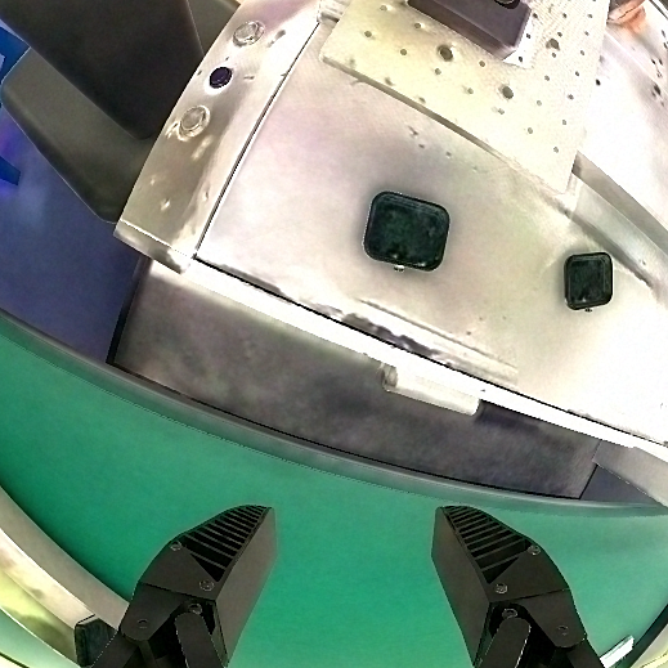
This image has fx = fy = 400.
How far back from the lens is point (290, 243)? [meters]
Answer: 0.208 m.
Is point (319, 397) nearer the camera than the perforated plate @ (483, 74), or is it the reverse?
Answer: The perforated plate @ (483, 74).
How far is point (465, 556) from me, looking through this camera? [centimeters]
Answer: 10.1 cm.
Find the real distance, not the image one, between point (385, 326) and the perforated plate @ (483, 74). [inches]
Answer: 5.8 in.
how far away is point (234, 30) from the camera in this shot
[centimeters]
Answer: 19.6 cm.
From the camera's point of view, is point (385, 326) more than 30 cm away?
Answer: No.
